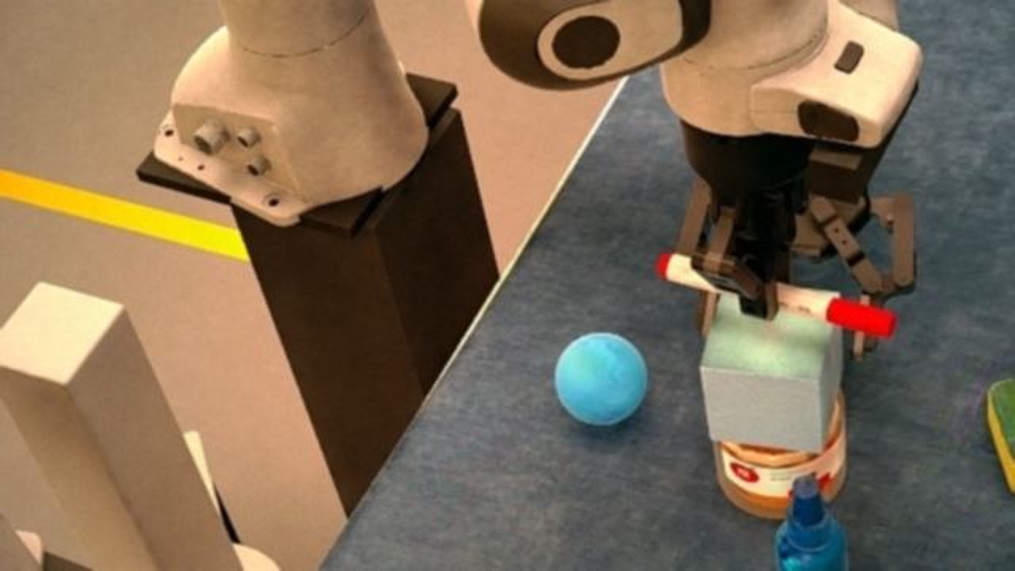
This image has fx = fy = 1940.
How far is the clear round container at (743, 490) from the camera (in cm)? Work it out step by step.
True span: about 8.0 cm
Edge pixels: (720, 483), (845, 467)
Apparent span = sqrt((845 - 720)^2 + (483 - 467)^2) = 126 px
Depth = focal length * true span / apparent span = 1940 * 8.0 / 126 = 123.2 cm
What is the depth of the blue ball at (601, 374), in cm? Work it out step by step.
True span: about 6.1 cm
Edge pixels: (601, 333), (601, 424)
Apparent span = 424 - 333 = 91 px
Depth = focal length * true span / apparent span = 1940 * 6.1 / 91 = 130.0 cm
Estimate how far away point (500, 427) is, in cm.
132.0
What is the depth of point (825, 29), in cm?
97.5
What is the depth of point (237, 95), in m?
1.453
